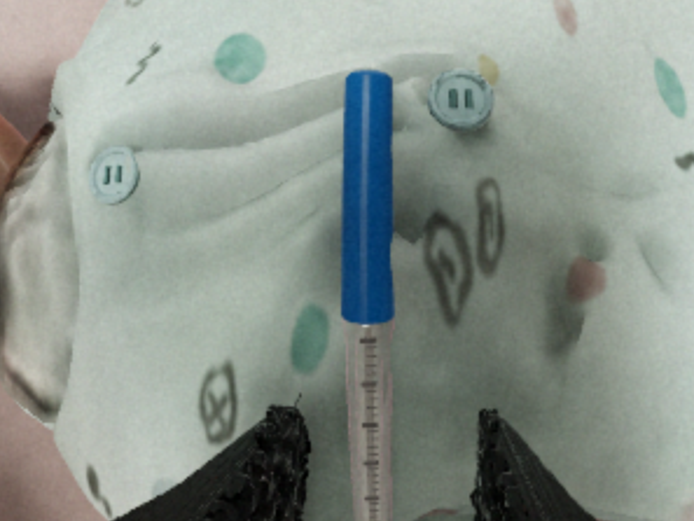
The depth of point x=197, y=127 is 97 millimeters.
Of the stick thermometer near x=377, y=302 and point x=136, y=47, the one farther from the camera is point x=136, y=47.
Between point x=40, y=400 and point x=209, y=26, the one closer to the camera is point x=209, y=26.
